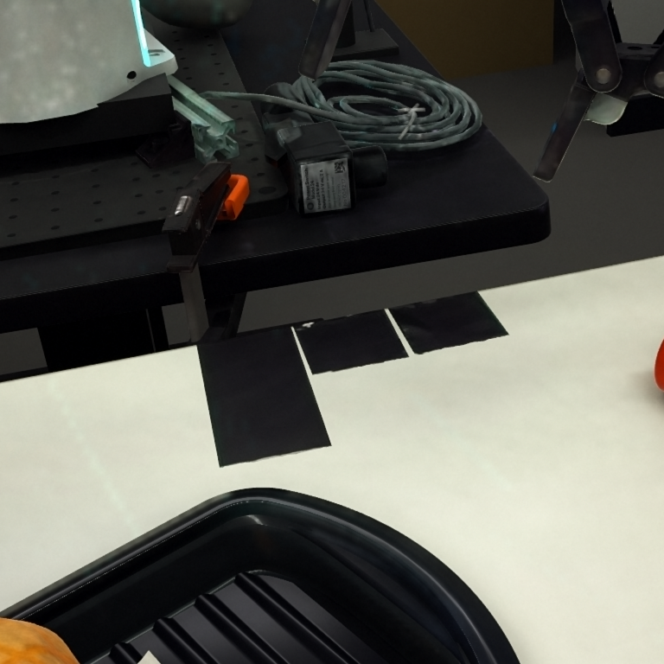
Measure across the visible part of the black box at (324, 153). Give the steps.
Actual size ≈ 7.1 cm
Edges: (265, 159), (382, 149)
Size in pixels = √((382 - 265)² + (159 - 149)²) = 117 px
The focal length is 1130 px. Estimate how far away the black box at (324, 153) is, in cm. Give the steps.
Distance from the camera = focal length × actual size / size in pixels = 1130 × 7.1 / 117 = 68.6 cm
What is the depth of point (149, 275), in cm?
64.1
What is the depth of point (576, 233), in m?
2.354
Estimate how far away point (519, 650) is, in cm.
38.8
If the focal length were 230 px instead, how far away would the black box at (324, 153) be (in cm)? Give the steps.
Distance from the camera = focal length × actual size / size in pixels = 230 × 7.1 / 117 = 14.0 cm
